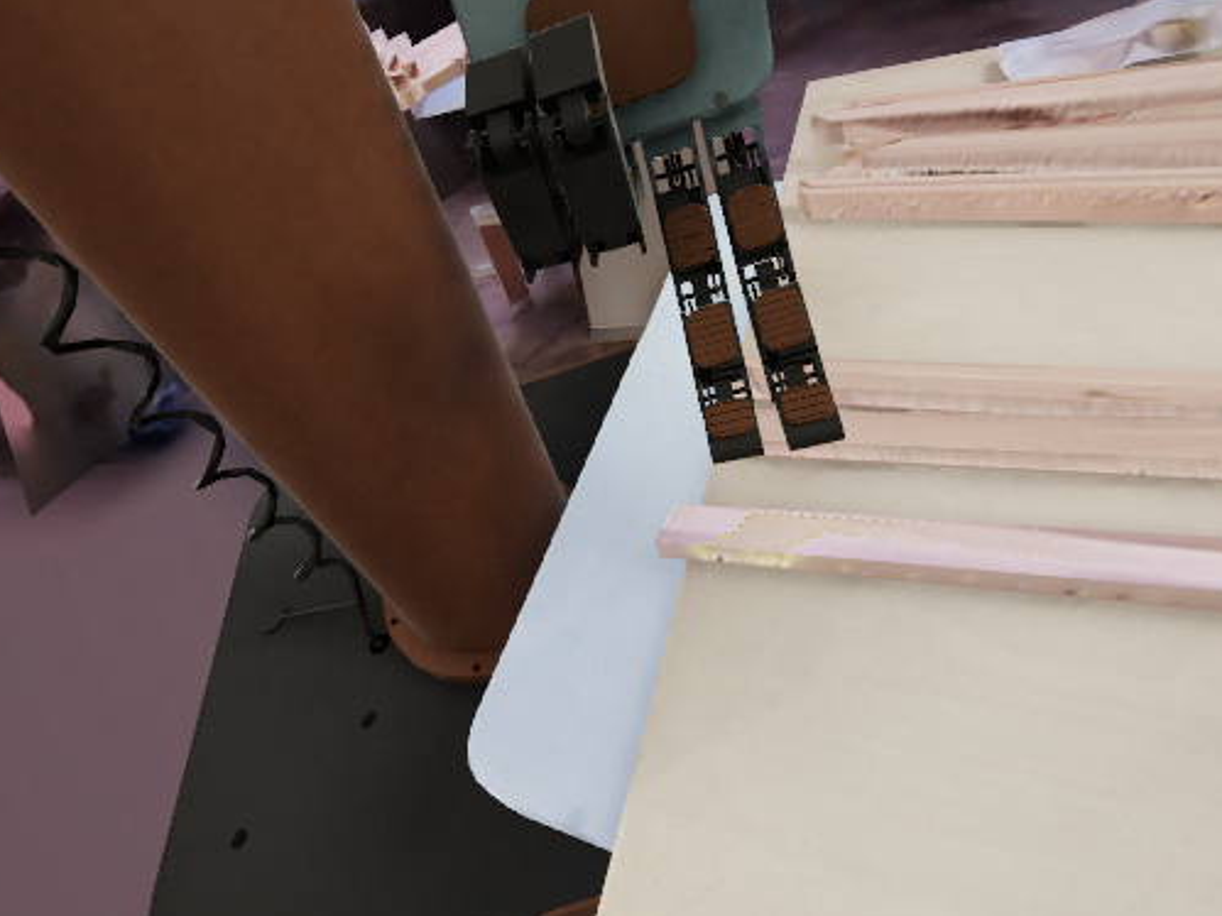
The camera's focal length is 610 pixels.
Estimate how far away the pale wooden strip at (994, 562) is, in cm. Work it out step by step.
Real span ≈ 2.5 cm
Opposite edges: (992, 590), (998, 524)
Span in pixels = √((998 − 992)² + (590 − 524)²) = 66 px
Depth = focal length × real span / span in pixels = 610 × 2.5 / 66 = 23.1 cm
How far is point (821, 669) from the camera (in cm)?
23.1
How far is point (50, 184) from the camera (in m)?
0.207
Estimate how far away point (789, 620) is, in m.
0.247
